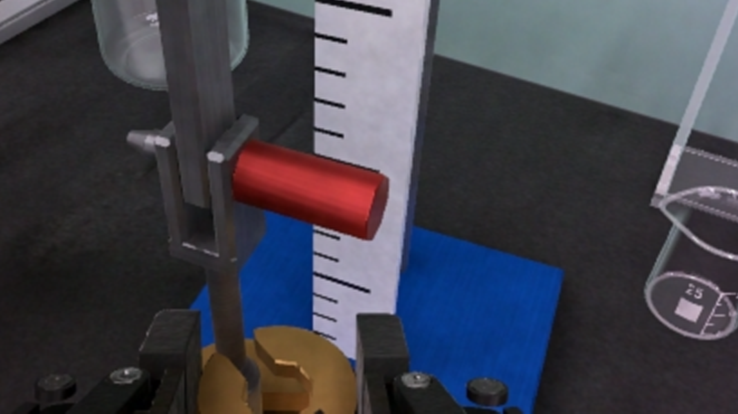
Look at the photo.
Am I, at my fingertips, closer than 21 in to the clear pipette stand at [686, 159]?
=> yes
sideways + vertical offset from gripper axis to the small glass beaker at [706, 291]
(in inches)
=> right by 5.9; down by 1.4
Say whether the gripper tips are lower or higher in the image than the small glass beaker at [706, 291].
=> lower
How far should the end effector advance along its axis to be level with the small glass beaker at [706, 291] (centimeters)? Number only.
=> 13.4
